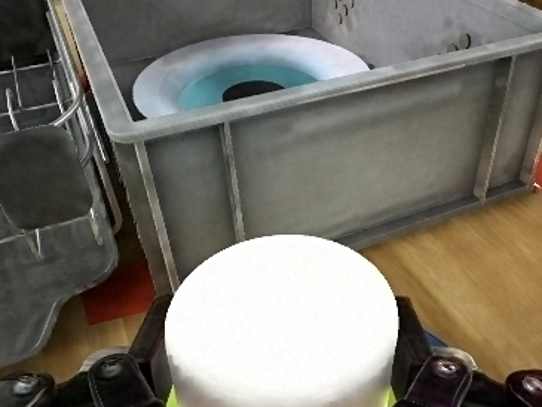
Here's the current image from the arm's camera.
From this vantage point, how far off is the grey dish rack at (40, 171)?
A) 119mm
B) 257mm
B) 257mm
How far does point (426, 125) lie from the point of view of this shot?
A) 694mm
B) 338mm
B) 338mm
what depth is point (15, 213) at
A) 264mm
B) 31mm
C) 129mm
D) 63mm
A) 264mm
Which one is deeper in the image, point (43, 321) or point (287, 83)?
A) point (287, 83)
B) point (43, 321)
A) point (287, 83)
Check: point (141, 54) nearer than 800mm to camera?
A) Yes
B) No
A) Yes
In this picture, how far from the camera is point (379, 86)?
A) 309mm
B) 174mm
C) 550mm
A) 309mm
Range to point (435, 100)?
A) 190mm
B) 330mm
B) 330mm
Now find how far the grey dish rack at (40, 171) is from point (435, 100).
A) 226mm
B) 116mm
A) 226mm
